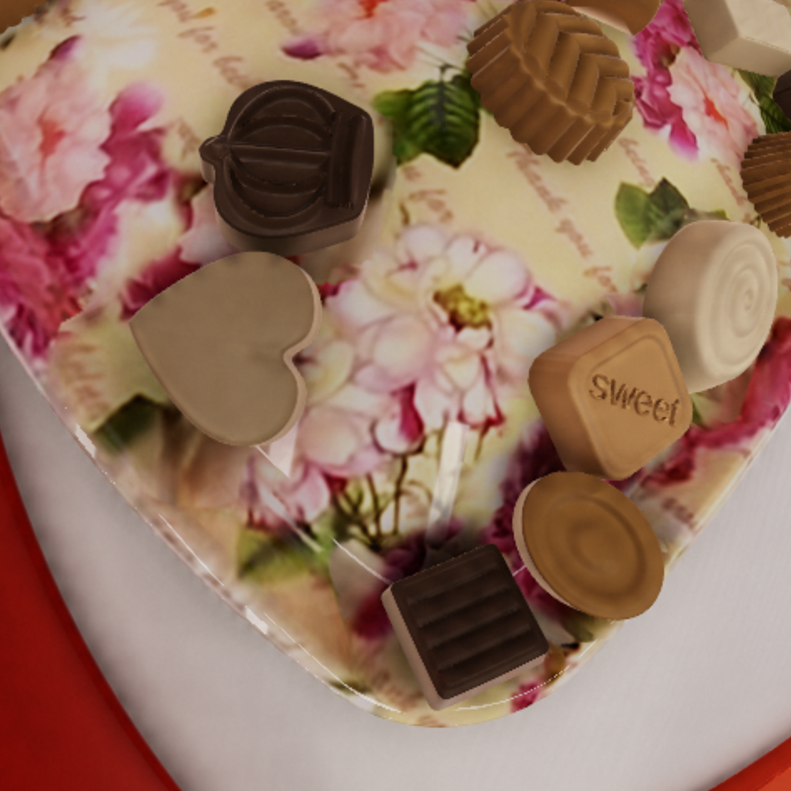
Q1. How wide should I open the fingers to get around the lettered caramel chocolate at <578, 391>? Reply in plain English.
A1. The real width of the lettered caramel chocolate at <578, 391> is roughly 2.6 centimeters.

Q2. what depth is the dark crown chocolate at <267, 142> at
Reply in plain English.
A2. The camera is separated from the dark crown chocolate at <267, 142> by 6.8 centimeters.

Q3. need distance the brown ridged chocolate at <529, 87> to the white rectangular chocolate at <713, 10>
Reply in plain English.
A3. The brown ridged chocolate at <529, 87> and the white rectangular chocolate at <713, 10> sit about 7.1 centimeters from each other.

